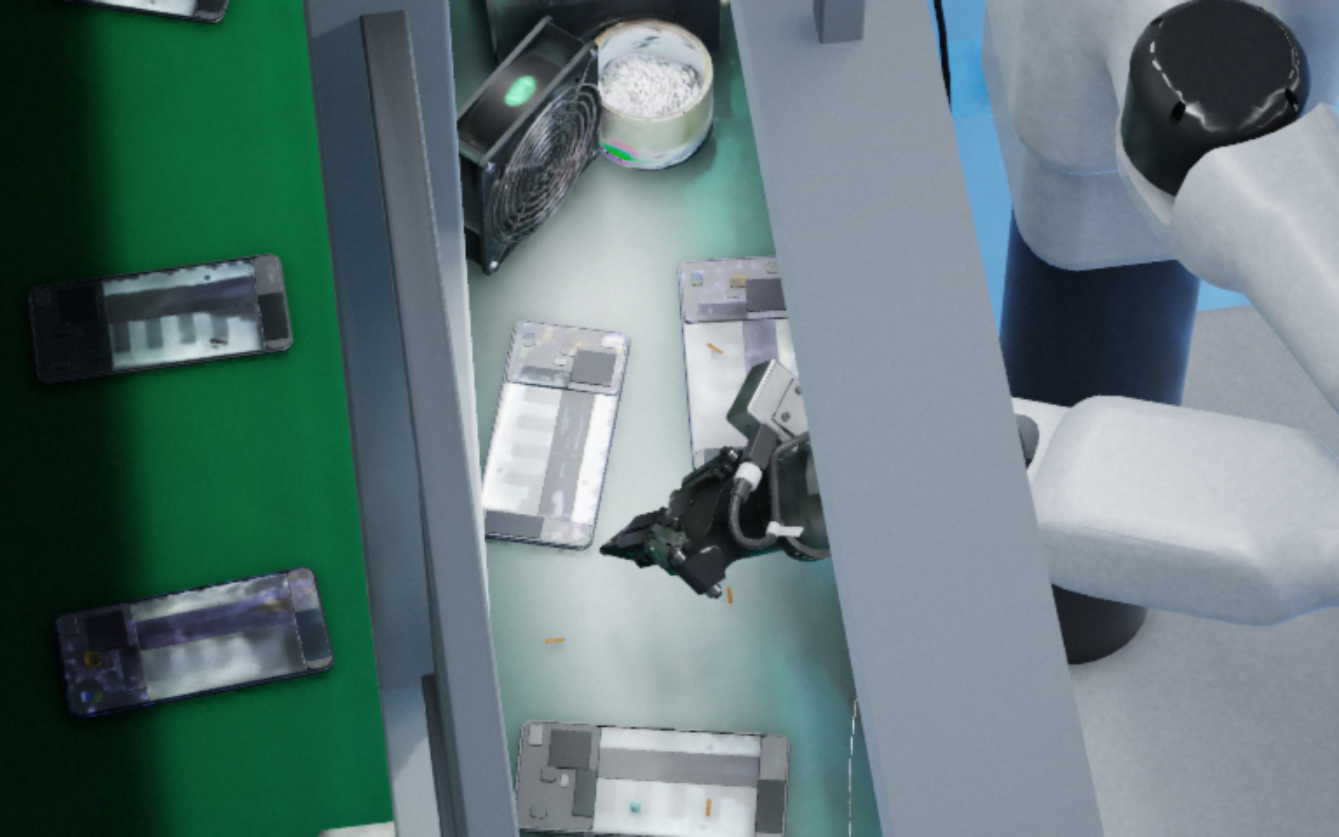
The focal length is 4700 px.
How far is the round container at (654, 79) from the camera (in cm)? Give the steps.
Actual size ≈ 9.9 cm
Edges: (652, 19), (657, 170)
Size in pixels = √((657 - 652)² + (170 - 19)²) = 151 px
Distance = focal length × actual size / size in pixels = 4700 × 9.9 / 151 = 308.1 cm
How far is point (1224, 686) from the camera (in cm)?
342.5
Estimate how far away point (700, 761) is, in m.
2.81
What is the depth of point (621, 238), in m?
3.03
